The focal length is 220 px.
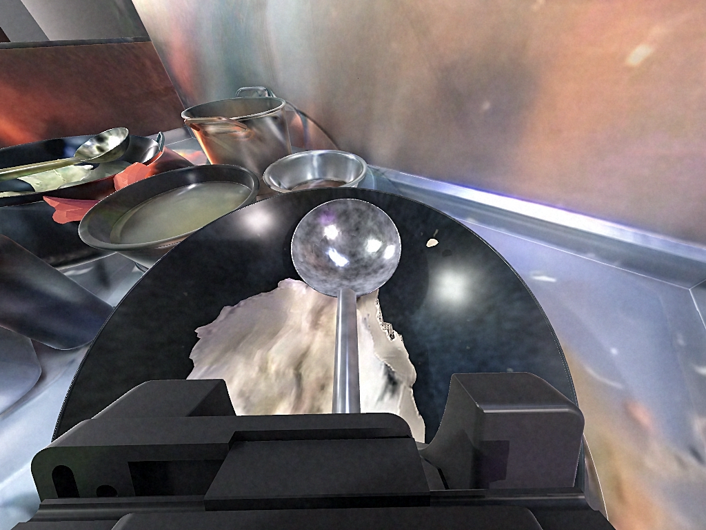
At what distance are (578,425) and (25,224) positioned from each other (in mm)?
727

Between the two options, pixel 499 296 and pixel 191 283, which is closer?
pixel 499 296

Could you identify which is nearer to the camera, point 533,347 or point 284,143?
point 533,347

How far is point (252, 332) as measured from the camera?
0.816ft

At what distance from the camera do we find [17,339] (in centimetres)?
27.5

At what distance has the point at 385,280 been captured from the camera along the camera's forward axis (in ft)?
0.776

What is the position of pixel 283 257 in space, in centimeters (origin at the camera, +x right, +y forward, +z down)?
(-9.4, 29.8, -1.1)

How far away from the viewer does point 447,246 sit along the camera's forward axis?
0.260 m

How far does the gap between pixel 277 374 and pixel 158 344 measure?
4.45 inches

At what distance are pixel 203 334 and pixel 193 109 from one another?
576 mm

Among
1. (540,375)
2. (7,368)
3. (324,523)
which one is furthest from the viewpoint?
(7,368)

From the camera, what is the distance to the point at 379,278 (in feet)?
0.817

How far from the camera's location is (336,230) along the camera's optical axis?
28.9 cm

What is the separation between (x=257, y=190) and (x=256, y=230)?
0.154 metres

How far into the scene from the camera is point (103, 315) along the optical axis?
31.4cm

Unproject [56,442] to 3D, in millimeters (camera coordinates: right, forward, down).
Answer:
(-47, 35, 28)

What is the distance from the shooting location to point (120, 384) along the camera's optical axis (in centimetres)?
17.5
